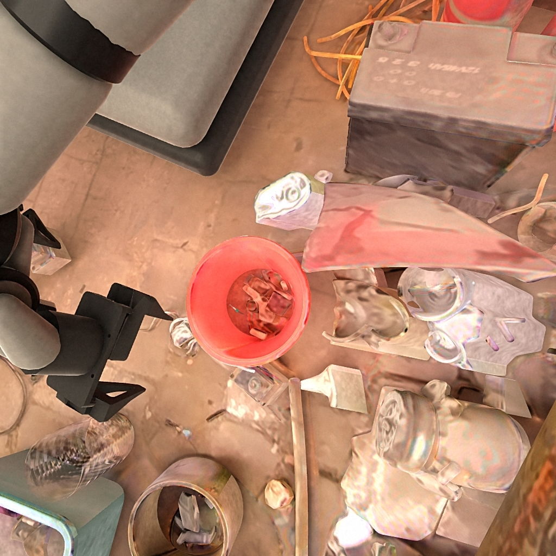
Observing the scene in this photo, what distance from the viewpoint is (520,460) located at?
0.410 meters

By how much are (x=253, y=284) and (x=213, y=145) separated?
0.788 ft

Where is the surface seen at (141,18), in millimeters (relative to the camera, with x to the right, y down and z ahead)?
(-64, -122, 157)

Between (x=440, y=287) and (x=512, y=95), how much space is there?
24.9 cm

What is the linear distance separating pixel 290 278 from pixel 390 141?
9.75 inches

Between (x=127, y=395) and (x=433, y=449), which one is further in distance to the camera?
(x=433, y=449)

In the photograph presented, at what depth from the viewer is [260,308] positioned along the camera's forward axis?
55.0 centimetres

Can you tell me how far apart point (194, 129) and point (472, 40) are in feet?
1.239

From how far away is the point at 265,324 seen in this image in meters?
0.555

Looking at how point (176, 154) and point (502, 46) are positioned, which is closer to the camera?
point (502, 46)

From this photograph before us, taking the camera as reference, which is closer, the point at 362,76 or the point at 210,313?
the point at 362,76

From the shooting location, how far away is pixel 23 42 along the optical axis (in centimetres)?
15.1

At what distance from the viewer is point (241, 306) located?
1.851 feet

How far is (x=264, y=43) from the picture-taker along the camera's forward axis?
560 mm

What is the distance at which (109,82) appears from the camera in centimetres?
18.0

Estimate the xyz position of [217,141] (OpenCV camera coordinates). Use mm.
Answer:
(-101, -226, 552)

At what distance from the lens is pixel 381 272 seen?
0.517 m
